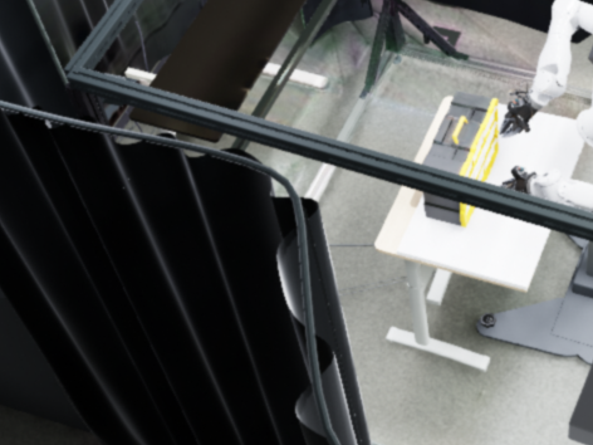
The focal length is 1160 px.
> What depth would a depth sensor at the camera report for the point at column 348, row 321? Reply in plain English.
503cm.
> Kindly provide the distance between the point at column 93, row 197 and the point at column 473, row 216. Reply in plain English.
Around 189cm.
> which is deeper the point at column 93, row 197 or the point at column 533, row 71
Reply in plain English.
That's the point at column 533, row 71.
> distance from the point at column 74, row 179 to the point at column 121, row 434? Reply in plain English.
About 183cm.
